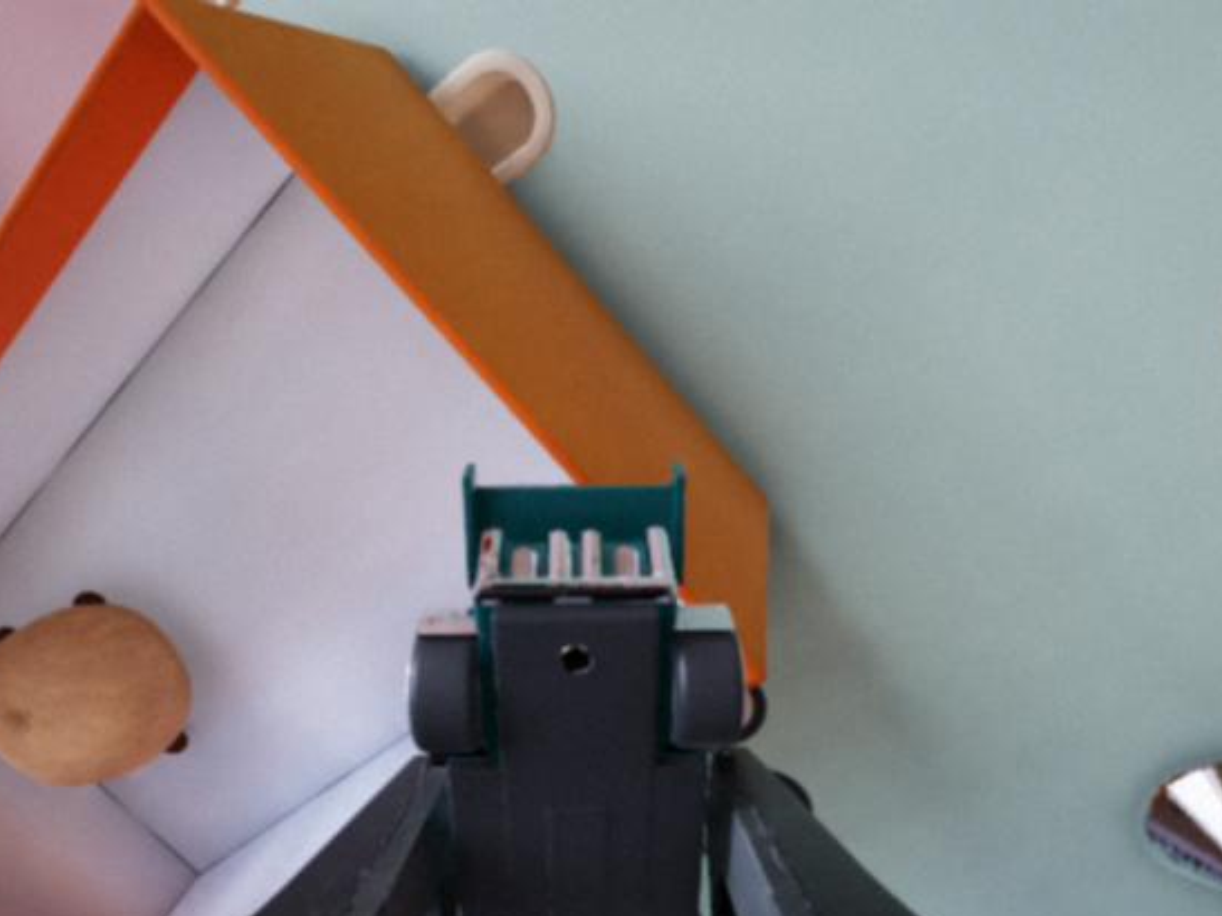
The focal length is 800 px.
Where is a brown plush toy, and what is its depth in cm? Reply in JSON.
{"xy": [36, 700], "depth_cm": 21.2}
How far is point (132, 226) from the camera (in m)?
0.144
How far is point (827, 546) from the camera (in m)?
0.185
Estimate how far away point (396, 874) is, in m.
0.066
